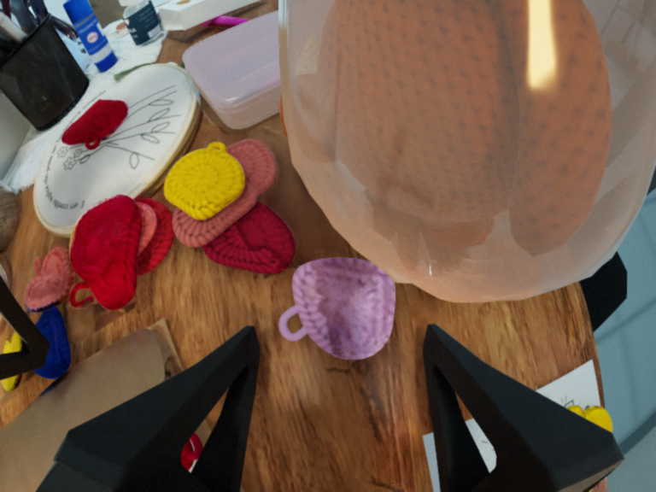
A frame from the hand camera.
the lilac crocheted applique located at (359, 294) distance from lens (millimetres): 128
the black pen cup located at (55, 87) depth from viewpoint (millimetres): 184
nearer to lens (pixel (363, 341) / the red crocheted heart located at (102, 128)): pixel (363, 341)
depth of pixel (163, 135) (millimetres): 166
